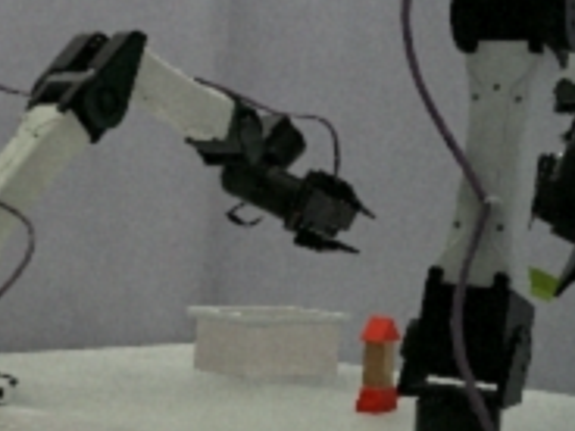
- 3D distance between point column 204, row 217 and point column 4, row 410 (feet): 3
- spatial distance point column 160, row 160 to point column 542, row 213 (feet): 3
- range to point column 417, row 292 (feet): 7
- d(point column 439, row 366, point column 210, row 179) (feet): 4
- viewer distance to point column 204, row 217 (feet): 7
